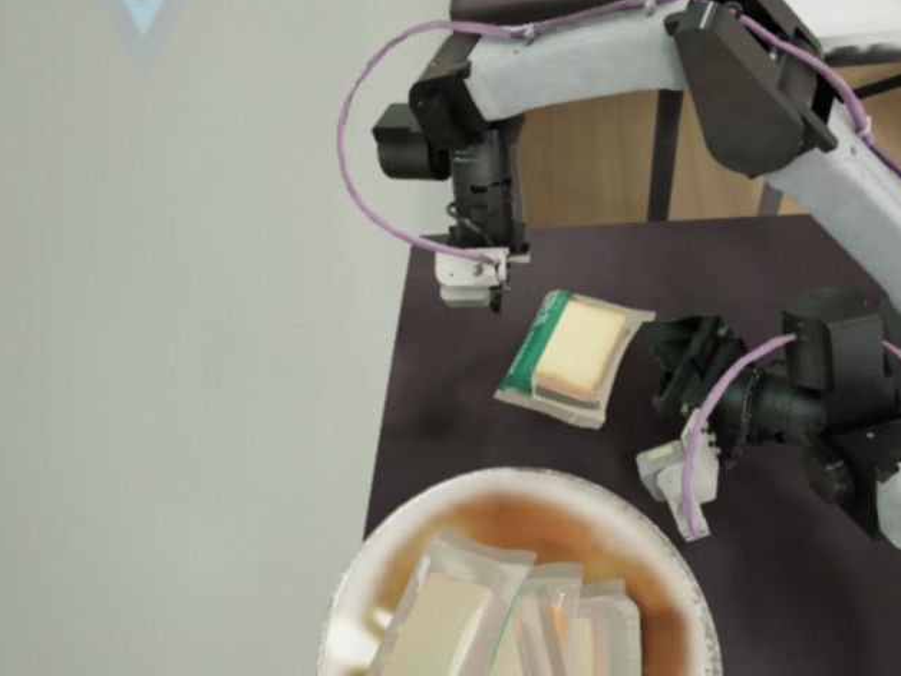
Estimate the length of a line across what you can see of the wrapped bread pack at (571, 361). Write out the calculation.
Actual size: about 13.8 cm
Edge pixels: (546, 413), (601, 299)
Size in pixels = sqrt((601 - 546)^2 + (413 - 299)^2) = 127 px
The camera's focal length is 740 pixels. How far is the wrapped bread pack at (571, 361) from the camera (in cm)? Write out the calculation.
Depth = focal length * actual size / size in pixels = 740 * 13.8 / 127 = 80.4 cm
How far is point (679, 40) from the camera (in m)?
0.468
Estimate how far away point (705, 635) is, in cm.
51.4
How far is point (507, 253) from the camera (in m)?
0.673
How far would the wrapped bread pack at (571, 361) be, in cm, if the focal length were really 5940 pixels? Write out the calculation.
Depth = focal length * actual size / size in pixels = 5940 * 13.8 / 127 = 645.4 cm
